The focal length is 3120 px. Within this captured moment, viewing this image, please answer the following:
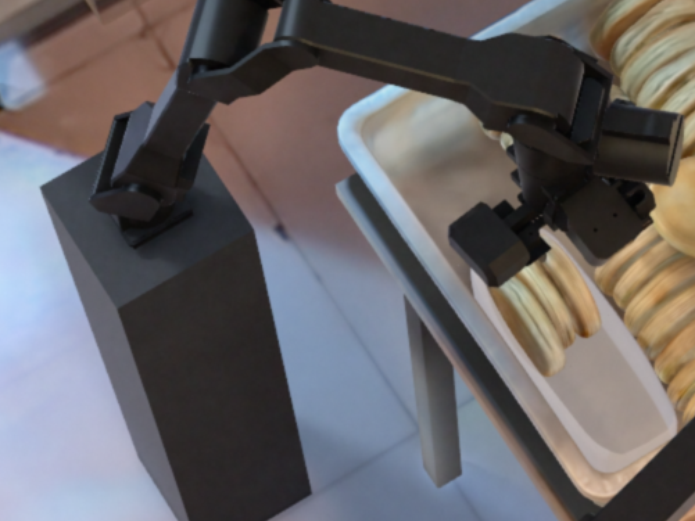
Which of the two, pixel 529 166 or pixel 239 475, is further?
pixel 239 475

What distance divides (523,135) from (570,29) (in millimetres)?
415

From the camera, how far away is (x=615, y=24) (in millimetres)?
2716

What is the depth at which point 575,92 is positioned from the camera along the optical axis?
2.344m

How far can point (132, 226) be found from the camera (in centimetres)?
273.5

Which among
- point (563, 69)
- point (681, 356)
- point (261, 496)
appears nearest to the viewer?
point (563, 69)

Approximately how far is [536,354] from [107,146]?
0.412 metres

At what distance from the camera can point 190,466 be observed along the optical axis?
3137 mm

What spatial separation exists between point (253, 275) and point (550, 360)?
13.78 inches

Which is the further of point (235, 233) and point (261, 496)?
point (261, 496)

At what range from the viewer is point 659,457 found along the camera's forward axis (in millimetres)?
2199

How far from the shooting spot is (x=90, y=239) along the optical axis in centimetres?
275.5

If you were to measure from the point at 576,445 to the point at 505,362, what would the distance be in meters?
0.093

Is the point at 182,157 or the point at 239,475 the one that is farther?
the point at 239,475

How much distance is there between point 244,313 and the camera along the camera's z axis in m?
2.893

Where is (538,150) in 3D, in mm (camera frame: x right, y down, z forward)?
(147, -85, 2391)

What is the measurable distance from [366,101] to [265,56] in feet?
1.064

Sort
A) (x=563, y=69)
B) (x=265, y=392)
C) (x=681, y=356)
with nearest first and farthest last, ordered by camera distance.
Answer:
(x=563, y=69)
(x=681, y=356)
(x=265, y=392)

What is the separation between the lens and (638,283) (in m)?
2.609

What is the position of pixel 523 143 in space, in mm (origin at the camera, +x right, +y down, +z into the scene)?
(135, -90, 2391)

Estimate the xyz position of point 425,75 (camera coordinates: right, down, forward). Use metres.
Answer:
(0.058, -0.139, 2.336)

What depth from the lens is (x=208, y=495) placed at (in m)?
3.234

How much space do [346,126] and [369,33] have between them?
32.5 centimetres
